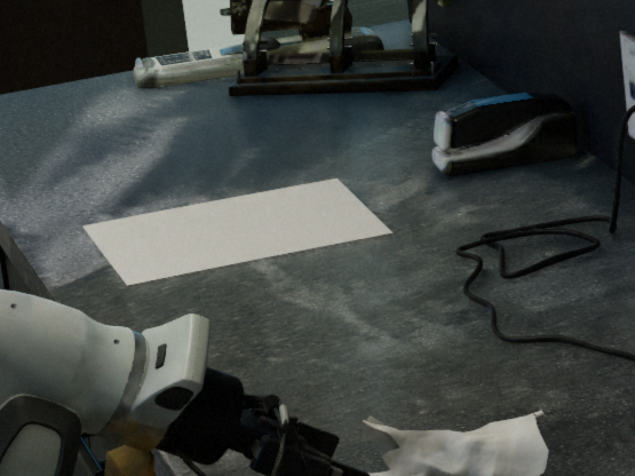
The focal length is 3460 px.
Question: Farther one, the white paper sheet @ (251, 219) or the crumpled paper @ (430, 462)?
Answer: white paper sheet

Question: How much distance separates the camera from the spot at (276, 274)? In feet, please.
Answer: 11

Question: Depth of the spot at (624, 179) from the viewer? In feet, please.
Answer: 12

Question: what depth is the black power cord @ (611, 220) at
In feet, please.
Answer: 11

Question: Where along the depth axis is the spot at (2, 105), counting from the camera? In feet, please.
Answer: 14

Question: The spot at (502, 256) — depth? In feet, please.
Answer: 11

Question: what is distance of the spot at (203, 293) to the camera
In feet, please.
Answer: 11

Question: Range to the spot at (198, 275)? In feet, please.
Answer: 12

